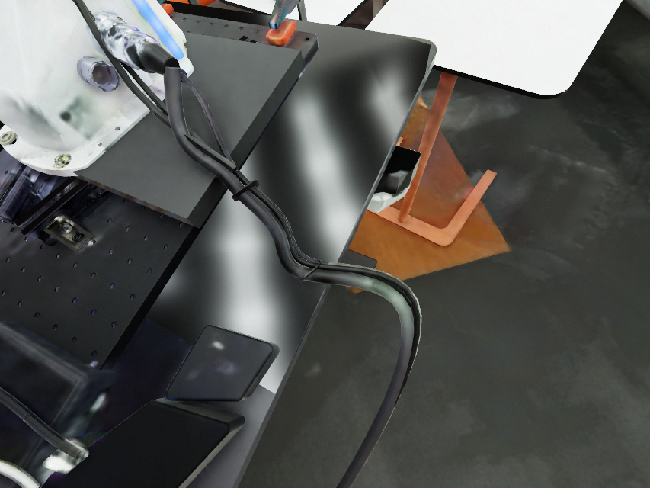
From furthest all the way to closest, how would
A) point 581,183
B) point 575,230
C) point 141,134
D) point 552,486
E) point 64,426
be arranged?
point 581,183 > point 575,230 > point 552,486 > point 141,134 > point 64,426

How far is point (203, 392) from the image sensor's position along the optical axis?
19.2 centimetres

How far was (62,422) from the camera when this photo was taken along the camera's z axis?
0.621 feet

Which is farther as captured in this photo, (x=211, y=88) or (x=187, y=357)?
(x=211, y=88)

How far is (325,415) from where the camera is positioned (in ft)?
2.838

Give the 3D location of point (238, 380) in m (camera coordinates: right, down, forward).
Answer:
(-0.061, 0.097, 0.192)

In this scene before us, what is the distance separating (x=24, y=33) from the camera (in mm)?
197

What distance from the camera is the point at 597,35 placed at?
19.62 inches

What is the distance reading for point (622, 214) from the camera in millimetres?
994

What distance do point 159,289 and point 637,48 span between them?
2.114m

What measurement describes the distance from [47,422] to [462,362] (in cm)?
96.9

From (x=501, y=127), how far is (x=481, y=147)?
0.463 feet

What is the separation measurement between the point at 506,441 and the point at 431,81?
4.862 ft

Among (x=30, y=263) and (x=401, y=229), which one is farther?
(x=401, y=229)

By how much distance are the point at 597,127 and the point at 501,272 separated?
0.787m

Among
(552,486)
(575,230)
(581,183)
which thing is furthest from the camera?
(581,183)

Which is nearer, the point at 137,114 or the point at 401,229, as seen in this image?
the point at 137,114

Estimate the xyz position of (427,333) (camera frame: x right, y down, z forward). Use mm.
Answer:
(344, 301, 921)

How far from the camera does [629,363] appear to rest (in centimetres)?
82.3

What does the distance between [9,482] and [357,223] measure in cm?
30.4

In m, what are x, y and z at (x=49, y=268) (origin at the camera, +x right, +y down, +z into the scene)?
(-0.266, 0.023, 0.258)

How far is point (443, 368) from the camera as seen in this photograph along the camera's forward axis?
2.872ft

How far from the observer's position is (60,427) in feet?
0.621
